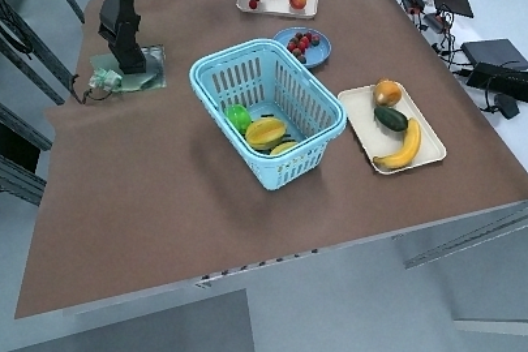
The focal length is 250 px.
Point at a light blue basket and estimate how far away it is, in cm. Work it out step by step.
Location: (231, 58)
Endpoints: (230, 48), (317, 164)
Size in pixels = √((317 − 230)² + (164 − 48)²) = 145 px
Real size ≈ 33.4 cm
Depth = focal length × real size / size in pixels = 250 × 33.4 / 145 = 57.6 cm
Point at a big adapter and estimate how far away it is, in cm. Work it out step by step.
Location: (523, 89)
Endpoints: (513, 97), (519, 73)
Size in pixels = √((519 − 513)² + (97 − 73)²) = 25 px
Real size ≈ 7.5 cm
Depth = focal length × real size / size in pixels = 250 × 7.5 / 25 = 75.0 cm
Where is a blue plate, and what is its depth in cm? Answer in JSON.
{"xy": [318, 51], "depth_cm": 86.8}
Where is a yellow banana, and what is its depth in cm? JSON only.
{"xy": [413, 127], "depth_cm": 68.2}
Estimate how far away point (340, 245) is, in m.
0.566
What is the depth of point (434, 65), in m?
0.873
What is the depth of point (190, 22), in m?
0.905
